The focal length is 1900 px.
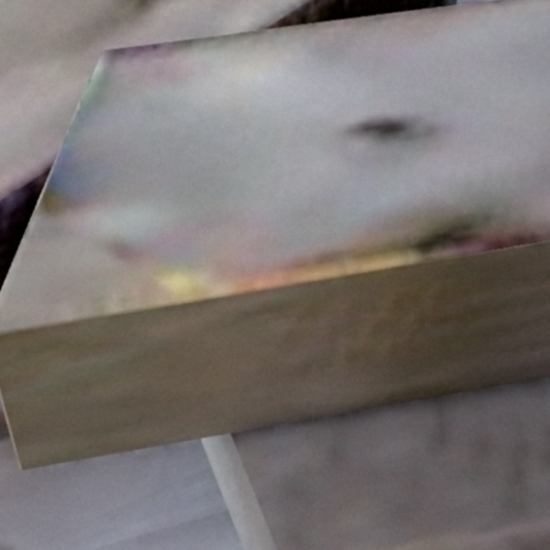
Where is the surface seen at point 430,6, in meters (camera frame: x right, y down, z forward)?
(0.033, -0.056, 0.396)

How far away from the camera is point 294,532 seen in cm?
30.0

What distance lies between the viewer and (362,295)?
0.286 metres

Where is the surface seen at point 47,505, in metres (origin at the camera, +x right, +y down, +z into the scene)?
(-0.041, 0.041, 0.348)

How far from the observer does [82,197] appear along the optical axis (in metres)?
0.290

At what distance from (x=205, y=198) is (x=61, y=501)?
8.3 cm

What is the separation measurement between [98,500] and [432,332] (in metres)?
0.082

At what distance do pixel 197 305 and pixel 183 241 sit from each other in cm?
1.1

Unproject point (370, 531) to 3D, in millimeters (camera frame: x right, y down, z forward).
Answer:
(15, 40, 300)

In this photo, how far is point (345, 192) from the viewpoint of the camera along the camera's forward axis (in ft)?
0.949

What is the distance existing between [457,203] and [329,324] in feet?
0.088

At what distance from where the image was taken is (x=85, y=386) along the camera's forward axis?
292 mm

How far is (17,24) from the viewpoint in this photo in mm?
363

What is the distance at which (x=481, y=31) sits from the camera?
308 millimetres

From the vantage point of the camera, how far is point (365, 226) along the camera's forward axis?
285 millimetres

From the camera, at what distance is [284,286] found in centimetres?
28.0
